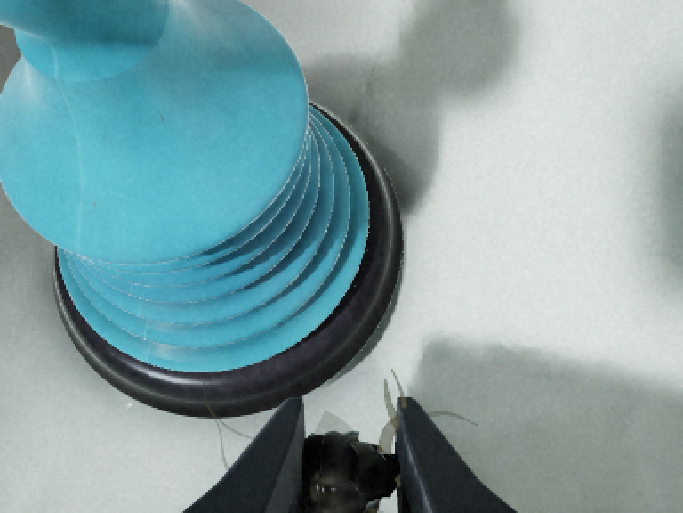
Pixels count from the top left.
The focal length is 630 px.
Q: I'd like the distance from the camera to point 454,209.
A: 7 inches
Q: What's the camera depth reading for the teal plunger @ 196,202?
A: 4 inches
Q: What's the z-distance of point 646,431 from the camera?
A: 5 inches
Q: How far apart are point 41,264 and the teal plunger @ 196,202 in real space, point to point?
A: 4 inches
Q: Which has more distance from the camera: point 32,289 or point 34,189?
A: Point 32,289
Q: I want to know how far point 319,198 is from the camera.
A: 6 inches
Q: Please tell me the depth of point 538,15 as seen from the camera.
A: 7 inches
